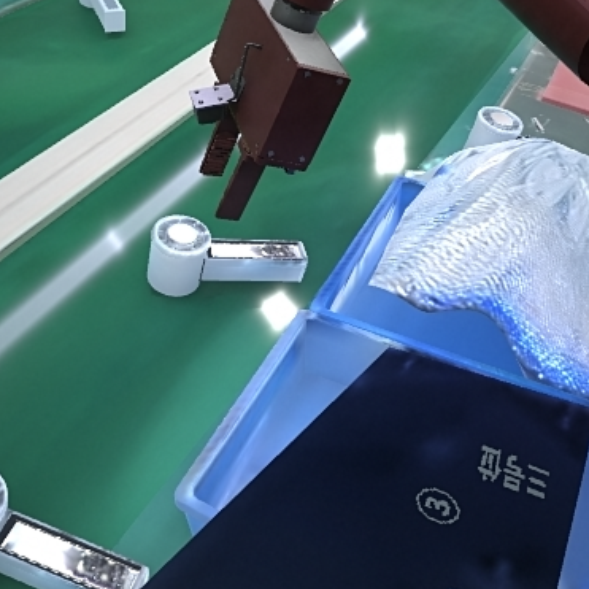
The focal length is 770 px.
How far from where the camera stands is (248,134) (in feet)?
1.907

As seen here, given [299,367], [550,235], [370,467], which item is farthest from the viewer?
[550,235]

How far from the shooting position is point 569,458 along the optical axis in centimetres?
56.9

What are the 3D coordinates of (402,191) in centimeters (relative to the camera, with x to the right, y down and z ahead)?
(11.2, -10.9, 80.5)

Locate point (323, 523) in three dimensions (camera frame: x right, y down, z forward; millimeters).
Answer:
(17, 145, 502)

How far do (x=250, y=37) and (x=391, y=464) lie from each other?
13.38 inches

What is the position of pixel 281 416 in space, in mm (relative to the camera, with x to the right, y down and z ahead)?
(-11, 99, 633)

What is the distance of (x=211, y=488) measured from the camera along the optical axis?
0.540 metres

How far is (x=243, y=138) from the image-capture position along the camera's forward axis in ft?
1.966

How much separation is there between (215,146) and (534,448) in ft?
1.179

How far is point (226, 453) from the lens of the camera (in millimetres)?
548

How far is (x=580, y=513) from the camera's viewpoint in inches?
24.03

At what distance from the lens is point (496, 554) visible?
0.506 m

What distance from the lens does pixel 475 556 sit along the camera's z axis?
0.503 meters

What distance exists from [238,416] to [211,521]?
0.086 m

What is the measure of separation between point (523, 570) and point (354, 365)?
0.682 ft

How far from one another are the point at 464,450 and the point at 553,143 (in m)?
0.410

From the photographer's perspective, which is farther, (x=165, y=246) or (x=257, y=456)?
(x=165, y=246)

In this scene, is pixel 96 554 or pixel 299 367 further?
pixel 299 367

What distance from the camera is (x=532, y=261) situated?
0.699 metres

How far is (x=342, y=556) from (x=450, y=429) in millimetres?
134

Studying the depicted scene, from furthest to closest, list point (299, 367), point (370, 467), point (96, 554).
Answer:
point (299, 367), point (370, 467), point (96, 554)

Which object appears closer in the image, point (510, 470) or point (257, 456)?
point (510, 470)
